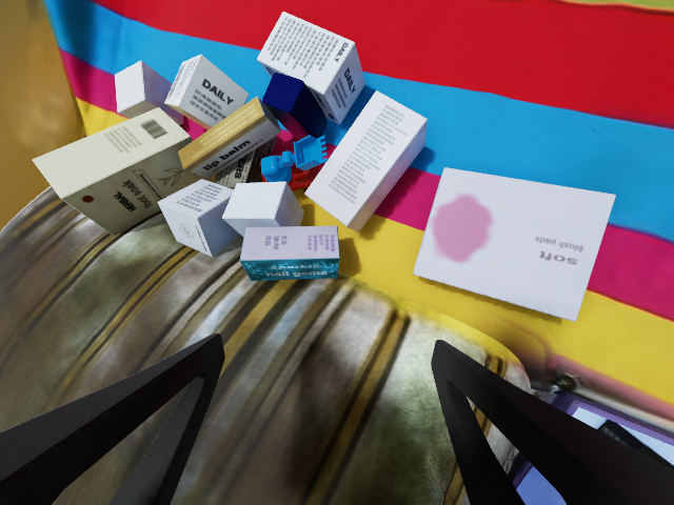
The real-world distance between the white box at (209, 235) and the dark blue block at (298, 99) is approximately twelve centimetres.
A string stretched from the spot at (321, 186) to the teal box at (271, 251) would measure six centimetres.
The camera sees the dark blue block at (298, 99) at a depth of seventeen centimetres.
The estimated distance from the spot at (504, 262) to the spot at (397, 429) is eleven centimetres.
